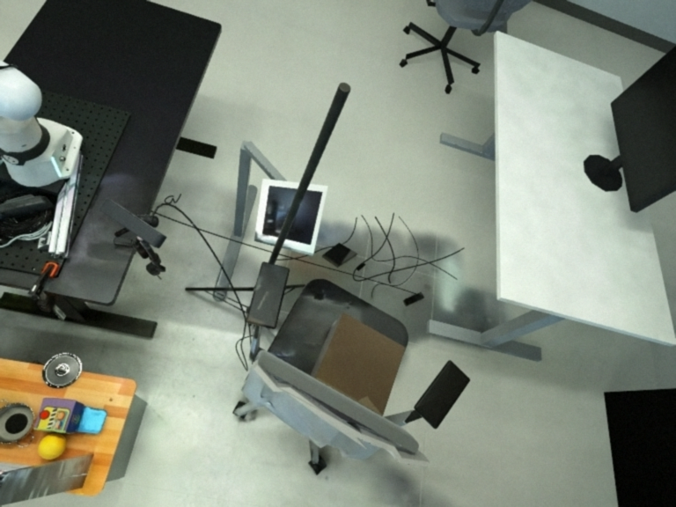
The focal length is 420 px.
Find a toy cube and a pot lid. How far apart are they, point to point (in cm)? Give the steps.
Toy cube: at (67, 415), depth ≈ 109.1 cm
Pot lid: at (65, 376), depth ≈ 119.4 cm
Offset across the image ≈ 9.9 cm
Depth offset = 119.4 - 109.1 = 10.3 cm
Distance = √(offset across the image² + depth offset²) = √(9.9² + 10.3²) = 14.3 cm
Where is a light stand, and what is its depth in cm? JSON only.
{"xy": [287, 225], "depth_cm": 111.7}
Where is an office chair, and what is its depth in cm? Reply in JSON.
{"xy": [295, 392], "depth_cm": 99.4}
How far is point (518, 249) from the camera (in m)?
1.611
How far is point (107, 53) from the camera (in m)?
1.524
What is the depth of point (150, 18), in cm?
164.1
